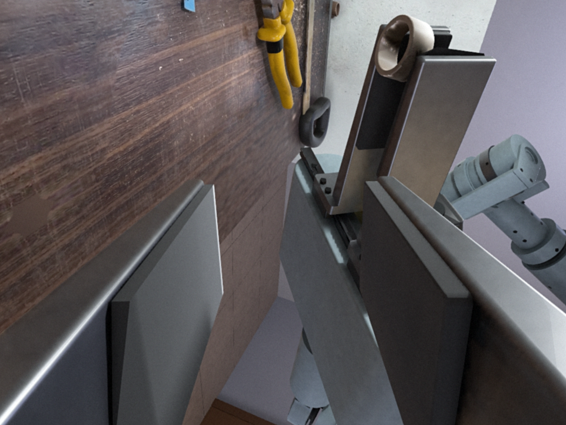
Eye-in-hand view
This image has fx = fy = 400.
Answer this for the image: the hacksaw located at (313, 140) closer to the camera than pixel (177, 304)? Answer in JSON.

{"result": false}

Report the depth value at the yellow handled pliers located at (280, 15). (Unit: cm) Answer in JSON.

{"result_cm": 41.8}

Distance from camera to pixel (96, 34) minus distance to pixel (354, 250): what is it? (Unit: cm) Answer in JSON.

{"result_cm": 5.1}

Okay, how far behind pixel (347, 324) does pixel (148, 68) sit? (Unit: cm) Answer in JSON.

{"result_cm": 9.3}

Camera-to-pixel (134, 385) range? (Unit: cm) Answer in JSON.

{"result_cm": 4.6}

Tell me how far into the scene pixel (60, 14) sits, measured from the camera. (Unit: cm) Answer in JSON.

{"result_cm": 21.3}

